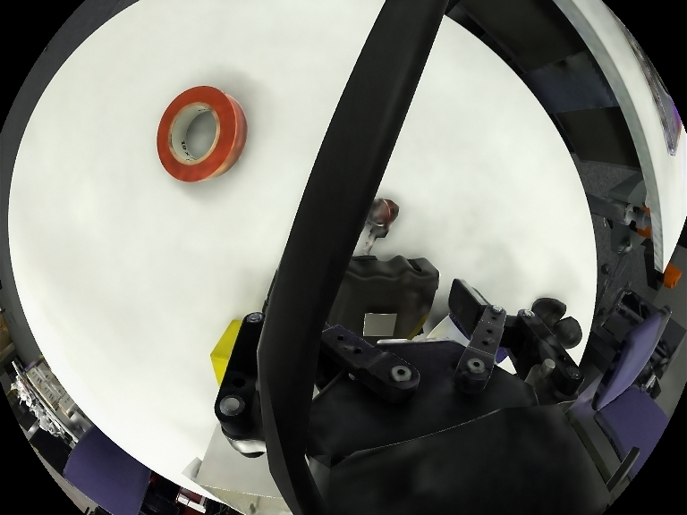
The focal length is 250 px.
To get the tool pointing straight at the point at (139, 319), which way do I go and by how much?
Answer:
left 25.1 cm; down 6.0 cm
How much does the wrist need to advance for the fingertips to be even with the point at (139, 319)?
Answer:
1.7 cm
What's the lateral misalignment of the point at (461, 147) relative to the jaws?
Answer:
right 5.3 cm
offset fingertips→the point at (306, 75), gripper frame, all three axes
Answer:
left 5.3 cm; up 14.0 cm; forward 1.8 cm
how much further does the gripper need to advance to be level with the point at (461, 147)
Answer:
1.7 cm
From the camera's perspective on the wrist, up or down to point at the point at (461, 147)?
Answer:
up
